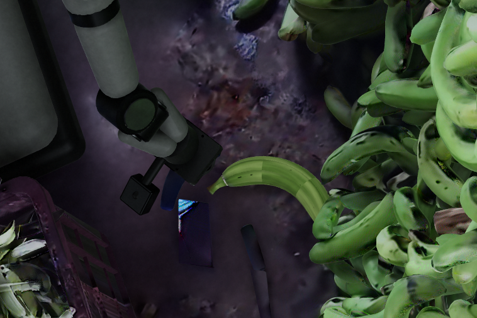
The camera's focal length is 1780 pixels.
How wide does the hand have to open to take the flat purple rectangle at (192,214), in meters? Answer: The flat purple rectangle at (192,214): about 0.05 m.
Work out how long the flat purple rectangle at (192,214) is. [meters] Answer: Roughly 0.09 m at its longest.
